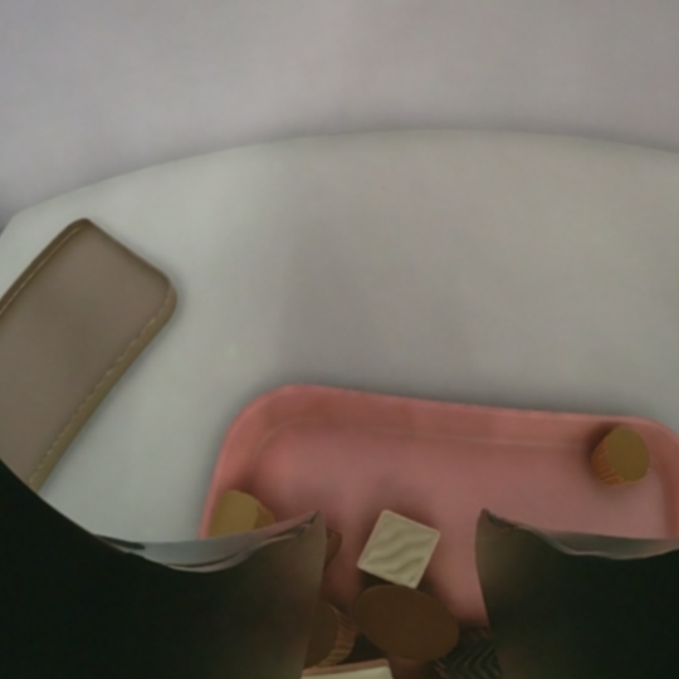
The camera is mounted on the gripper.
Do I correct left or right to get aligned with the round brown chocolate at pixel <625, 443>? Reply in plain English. From the hand's current position, the round brown chocolate at pixel <625, 443> is to the right.
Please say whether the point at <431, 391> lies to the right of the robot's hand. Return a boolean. true
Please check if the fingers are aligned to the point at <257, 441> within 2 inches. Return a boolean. false
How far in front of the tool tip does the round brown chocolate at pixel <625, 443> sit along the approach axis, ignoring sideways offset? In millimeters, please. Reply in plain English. The approach depth from the fingertips to the round brown chocolate at pixel <625, 443> is about 38 millimeters.
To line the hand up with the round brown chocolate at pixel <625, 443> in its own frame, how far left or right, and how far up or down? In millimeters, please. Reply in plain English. To center the round brown chocolate at pixel <625, 443> on the tool axis, the gripper moves 99 millimeters to the right and 15 millimeters down.
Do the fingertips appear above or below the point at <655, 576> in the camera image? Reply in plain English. In the camera image, the fingertips are above the point at <655, 576>.
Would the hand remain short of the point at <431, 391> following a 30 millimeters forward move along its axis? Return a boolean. true
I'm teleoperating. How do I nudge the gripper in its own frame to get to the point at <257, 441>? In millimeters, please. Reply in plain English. Using the gripper's own axes, the move from the fingertips to the point at <257, 441> is 65 millimeters to the left, 21 millimeters down and 53 millimeters forward.
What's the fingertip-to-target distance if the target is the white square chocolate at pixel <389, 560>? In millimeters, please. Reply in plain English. The Euclidean distance from the gripper fingertips to the white square chocolate at pixel <389, 560> is 40 millimeters.
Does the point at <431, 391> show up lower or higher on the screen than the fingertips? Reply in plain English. The point at <431, 391> is higher in the image.
